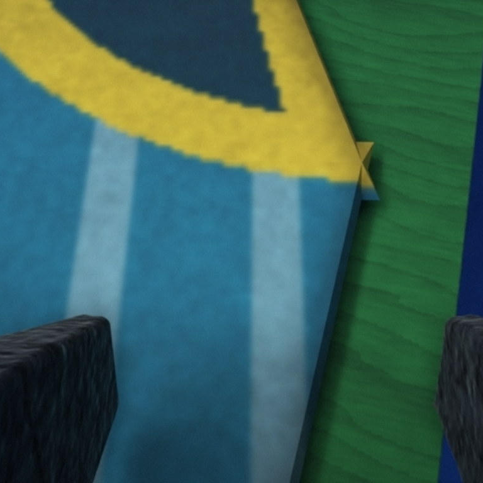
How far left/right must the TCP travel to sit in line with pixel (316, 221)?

About 6 mm to the right, I think.

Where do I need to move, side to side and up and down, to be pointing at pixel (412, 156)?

Shift 24 mm to the right and 6 mm up.

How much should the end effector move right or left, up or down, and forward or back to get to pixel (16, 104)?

Estimate: 43 mm to the left, 15 mm up and 49 mm forward.

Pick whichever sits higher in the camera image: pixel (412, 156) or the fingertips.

In the camera image, pixel (412, 156) appears higher than the fingertips.

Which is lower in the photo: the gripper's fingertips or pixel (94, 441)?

In the photo, pixel (94, 441) appears lower than the gripper's fingertips.

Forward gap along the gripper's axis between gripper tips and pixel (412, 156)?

It's 47 mm.

